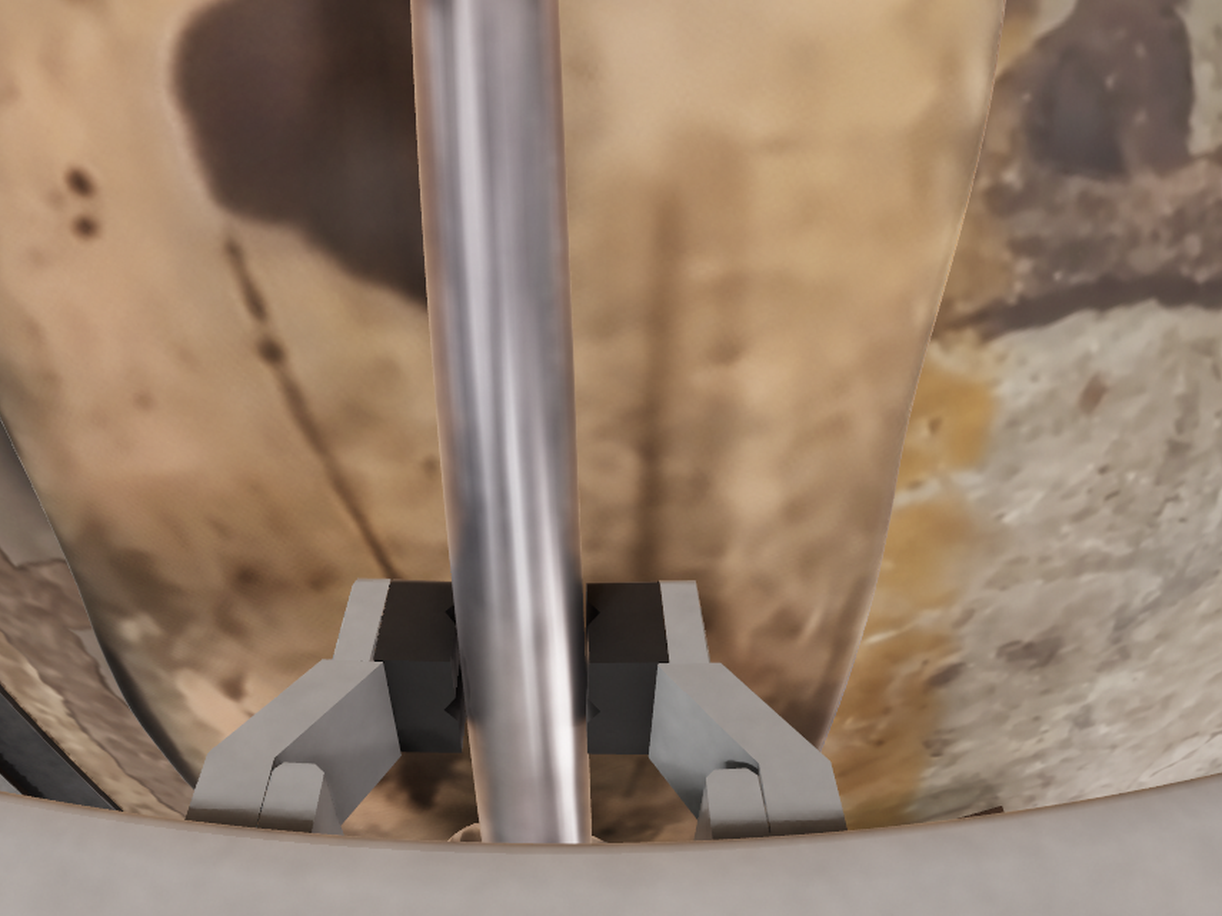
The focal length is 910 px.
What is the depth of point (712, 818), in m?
0.084
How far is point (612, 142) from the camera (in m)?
0.122
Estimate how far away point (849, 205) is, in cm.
12.5
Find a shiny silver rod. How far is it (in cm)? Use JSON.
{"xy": [499, 543], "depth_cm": 9.3}
